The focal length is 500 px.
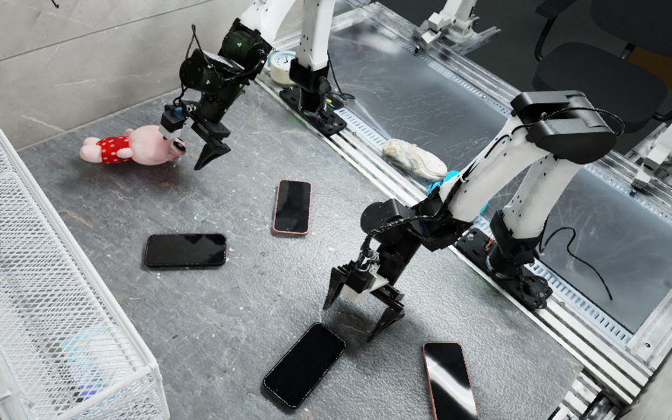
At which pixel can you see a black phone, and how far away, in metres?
(312, 350), 0.870 metres

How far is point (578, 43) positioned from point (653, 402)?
1.855m

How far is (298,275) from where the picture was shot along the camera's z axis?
0.978m

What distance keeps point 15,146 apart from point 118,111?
0.240 m

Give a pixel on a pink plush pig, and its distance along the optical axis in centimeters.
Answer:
(118, 149), 105.4 centimeters

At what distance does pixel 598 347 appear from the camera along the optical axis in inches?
37.00

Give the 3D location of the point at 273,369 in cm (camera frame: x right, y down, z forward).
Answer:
(-10.4, 26.6, 84.0)

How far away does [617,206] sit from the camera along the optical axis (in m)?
1.179

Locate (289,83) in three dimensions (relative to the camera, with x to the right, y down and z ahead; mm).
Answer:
(-124, -335, 1337)

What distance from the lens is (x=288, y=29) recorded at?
151.5cm

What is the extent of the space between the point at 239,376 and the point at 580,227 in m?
0.797

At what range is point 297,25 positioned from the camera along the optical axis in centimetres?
153.7

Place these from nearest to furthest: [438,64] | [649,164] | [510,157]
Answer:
[510,157], [649,164], [438,64]

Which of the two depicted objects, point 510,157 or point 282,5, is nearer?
point 510,157

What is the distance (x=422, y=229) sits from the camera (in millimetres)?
855

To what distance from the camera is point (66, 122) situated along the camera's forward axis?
122.2 centimetres

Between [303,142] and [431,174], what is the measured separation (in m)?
0.319

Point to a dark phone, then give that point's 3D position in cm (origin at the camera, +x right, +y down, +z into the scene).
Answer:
(456, 380), at (20.5, 29.0, 86.0)

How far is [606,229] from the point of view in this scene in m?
1.129
